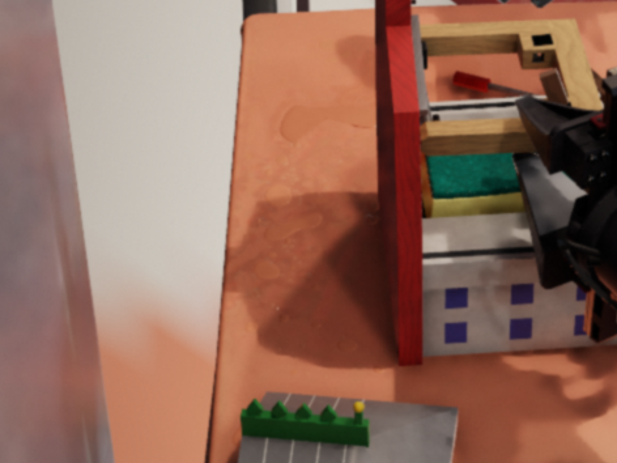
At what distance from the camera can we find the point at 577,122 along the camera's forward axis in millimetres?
901

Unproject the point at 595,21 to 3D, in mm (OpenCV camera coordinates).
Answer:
(214, -157, 1339)

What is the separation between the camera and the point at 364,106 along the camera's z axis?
1265mm

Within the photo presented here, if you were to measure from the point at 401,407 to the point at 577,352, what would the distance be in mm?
124

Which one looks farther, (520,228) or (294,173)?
(294,173)

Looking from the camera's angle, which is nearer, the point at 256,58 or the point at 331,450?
the point at 331,450

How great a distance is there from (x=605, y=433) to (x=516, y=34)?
0.788 feet

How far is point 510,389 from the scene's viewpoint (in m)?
1.035

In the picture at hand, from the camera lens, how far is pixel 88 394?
1.641 feet

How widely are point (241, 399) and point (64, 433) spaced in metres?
0.580

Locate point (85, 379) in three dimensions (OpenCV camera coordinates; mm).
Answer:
(-61, 41, 496)

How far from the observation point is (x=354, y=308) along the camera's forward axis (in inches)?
43.18

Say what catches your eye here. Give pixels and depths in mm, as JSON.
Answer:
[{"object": "house", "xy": [456, 284], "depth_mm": 1017}, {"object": "rod", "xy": [468, 81], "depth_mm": 1270}]

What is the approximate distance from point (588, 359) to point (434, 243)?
11.9cm

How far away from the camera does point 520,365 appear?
3.447 ft

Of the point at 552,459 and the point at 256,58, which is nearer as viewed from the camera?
the point at 552,459

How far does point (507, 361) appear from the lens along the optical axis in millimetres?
1054

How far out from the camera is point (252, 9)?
1630 mm
